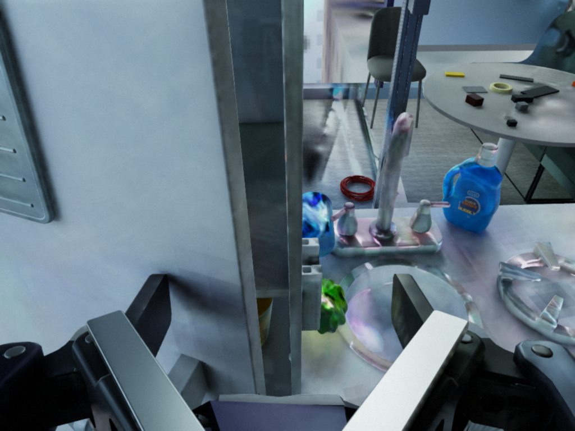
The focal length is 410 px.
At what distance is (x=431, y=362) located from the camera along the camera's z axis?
93 mm

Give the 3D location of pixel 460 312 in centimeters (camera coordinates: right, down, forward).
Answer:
(20.6, 11.5, 48.8)

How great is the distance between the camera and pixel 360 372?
1.367 ft

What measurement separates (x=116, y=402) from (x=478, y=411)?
0.298ft

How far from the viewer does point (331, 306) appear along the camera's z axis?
0.441 metres

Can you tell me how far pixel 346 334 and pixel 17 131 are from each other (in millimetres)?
387

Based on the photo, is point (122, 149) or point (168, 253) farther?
point (168, 253)

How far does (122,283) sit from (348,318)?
0.377 m

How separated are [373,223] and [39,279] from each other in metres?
0.433

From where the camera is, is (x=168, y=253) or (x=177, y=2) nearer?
(x=177, y=2)

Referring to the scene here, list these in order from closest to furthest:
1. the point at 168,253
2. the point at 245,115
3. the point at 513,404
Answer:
the point at 513,404, the point at 168,253, the point at 245,115

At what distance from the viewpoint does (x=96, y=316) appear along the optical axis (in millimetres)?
199

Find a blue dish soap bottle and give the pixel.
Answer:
(478, 201)

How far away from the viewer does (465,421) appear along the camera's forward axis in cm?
11.3

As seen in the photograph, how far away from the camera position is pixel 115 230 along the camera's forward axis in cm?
14.8

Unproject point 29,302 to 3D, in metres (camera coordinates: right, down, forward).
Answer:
(-0.138, 0.046, 0.219)

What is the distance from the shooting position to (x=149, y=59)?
9.8cm

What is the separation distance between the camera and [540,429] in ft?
0.356
